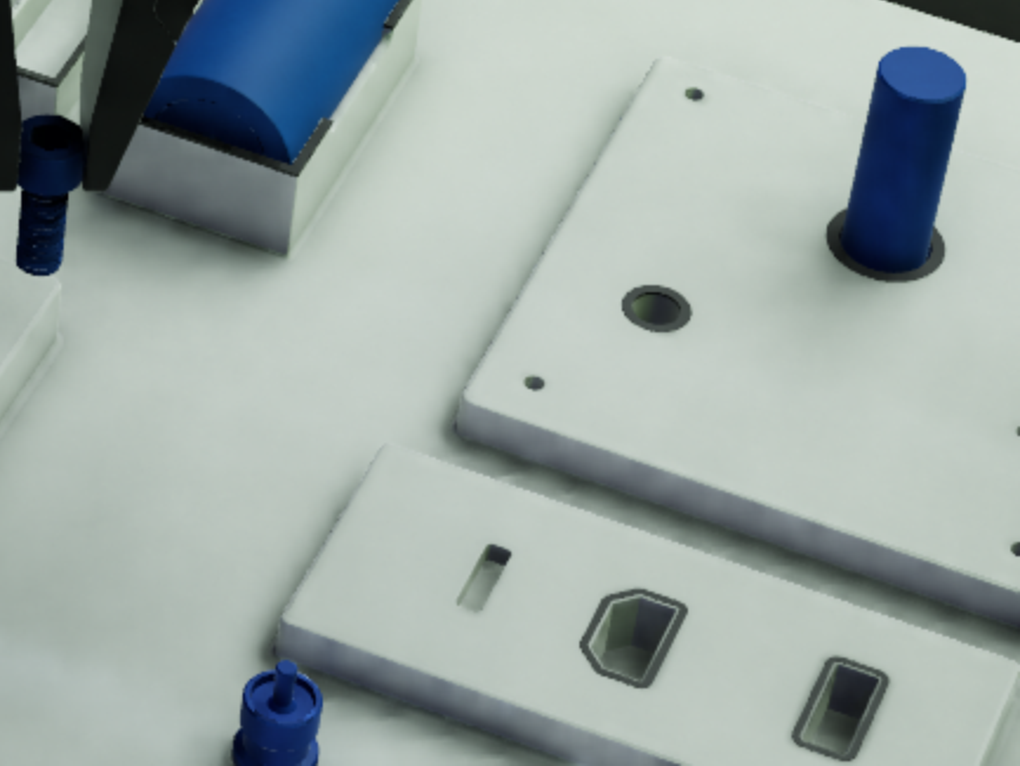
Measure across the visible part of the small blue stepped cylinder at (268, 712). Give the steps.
Actual size ≈ 1.3 cm
Edges: (240, 712), (322, 712)
Size in pixels = 322 - 240 = 82 px
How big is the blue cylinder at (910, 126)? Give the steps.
Actual size ≈ 4.4 cm
Edges: (879, 270), (928, 47)
Size in pixels = √((928 - 879)² + (270 - 47)²) = 228 px
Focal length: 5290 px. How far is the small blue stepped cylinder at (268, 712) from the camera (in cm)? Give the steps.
Depth = focal length × actual size / size in pixels = 5290 × 1.3 / 82 = 83.9 cm
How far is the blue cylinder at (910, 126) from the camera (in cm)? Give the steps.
Depth = focal length × actual size / size in pixels = 5290 × 4.4 / 228 = 102.1 cm
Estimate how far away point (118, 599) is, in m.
0.900
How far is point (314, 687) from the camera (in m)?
0.867
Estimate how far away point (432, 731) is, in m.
0.882
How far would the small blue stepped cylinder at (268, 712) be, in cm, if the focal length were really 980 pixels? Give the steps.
Depth = focal length × actual size / size in pixels = 980 × 1.3 / 82 = 15.5 cm
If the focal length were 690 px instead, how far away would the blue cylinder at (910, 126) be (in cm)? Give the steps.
Depth = focal length × actual size / size in pixels = 690 × 4.4 / 228 = 13.3 cm
